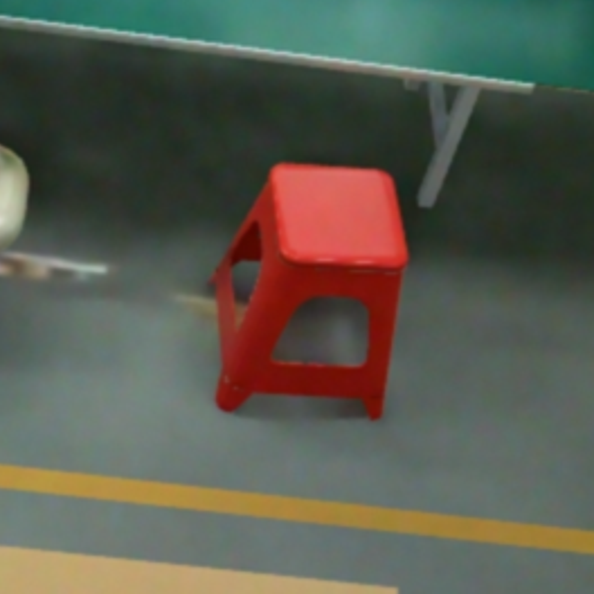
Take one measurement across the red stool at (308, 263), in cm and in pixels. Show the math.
Physical size ≈ 51.5 cm
Edges: (302, 395), (313, 164)
Apparent size = √((313 − 302)² + (395 − 164)²) = 231 px
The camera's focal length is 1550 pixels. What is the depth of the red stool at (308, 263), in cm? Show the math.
Depth = focal length × physical size / apparent size = 1550 × 51.5 / 231 = 345.6 cm
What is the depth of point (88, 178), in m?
3.897
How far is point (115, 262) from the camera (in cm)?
372.1
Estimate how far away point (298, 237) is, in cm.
320.6
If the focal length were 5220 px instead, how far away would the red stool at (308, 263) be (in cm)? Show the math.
Depth = focal length × physical size / apparent size = 5220 × 51.5 / 231 = 1163.8 cm
